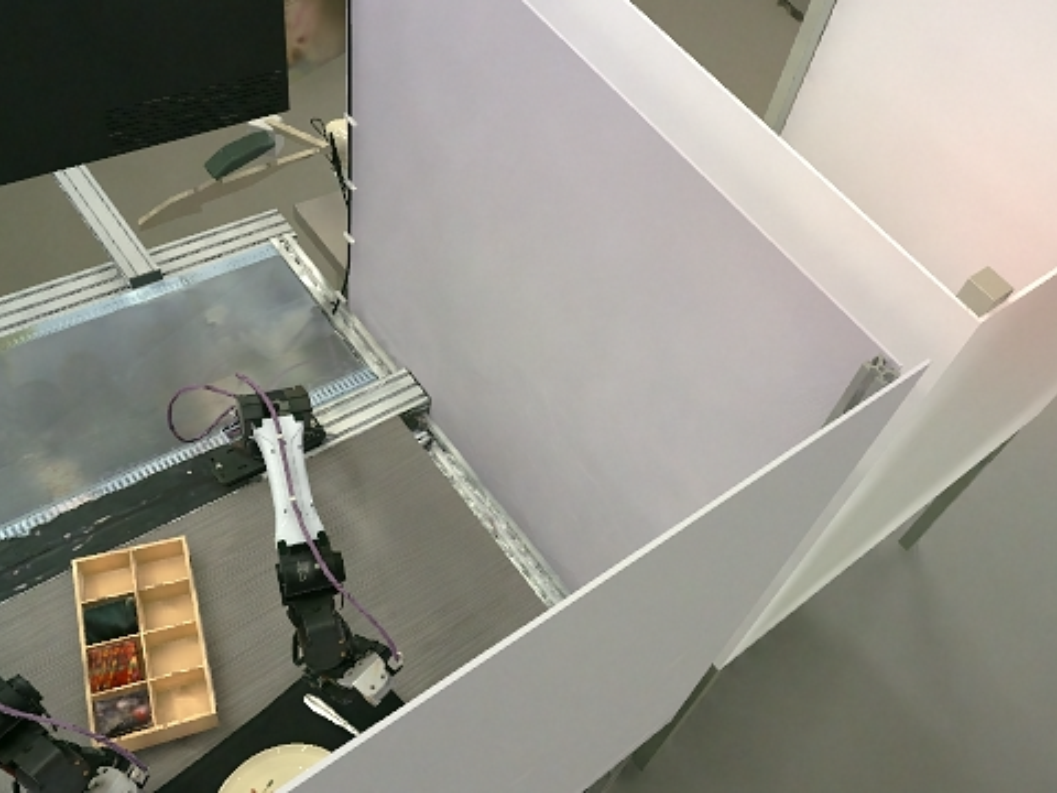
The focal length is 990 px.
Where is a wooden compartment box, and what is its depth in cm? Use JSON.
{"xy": [166, 653], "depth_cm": 154.0}
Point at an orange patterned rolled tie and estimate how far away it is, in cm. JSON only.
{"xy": [109, 664], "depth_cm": 144.9}
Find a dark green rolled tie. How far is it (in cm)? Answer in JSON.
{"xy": [117, 613], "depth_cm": 150.2}
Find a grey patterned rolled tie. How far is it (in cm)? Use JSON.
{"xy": [124, 717], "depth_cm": 142.4}
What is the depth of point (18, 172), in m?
1.487
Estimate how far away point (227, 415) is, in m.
1.818
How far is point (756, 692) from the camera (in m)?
2.586
